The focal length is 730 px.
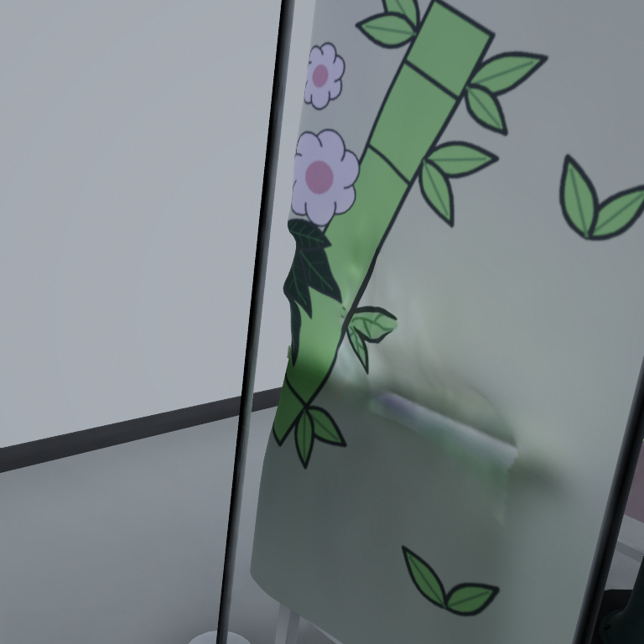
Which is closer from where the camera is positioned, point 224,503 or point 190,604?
point 190,604

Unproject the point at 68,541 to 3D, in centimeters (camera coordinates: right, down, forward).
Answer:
(-68.4, 59.1, 197.0)

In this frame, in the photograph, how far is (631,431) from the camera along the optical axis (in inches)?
35.93

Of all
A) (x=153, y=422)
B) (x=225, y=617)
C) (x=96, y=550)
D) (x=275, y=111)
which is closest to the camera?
(x=275, y=111)

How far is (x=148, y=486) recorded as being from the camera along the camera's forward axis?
2302mm

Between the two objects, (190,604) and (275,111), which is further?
(190,604)

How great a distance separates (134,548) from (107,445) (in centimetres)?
62.9

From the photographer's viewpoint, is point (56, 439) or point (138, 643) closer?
point (138, 643)

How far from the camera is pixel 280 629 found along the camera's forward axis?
1.60m

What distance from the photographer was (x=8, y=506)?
2.09m

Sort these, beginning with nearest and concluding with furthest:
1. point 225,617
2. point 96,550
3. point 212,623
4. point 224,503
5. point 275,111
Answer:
point 275,111, point 225,617, point 212,623, point 96,550, point 224,503

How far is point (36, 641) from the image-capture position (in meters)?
1.60

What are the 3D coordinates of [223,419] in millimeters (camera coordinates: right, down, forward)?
(-388, 385, 2877)

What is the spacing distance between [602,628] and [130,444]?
1.68m

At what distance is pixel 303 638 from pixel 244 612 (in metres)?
0.16

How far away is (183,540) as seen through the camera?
6.695ft

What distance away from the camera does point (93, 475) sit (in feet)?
7.65

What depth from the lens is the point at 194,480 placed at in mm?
2375

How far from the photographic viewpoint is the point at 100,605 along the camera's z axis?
5.695 feet

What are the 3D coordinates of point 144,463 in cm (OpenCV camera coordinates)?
(-59.5, 47.4, 244.9)

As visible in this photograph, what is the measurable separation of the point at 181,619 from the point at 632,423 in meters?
1.23

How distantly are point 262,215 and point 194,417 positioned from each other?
1.56m

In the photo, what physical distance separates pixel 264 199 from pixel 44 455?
1.44m
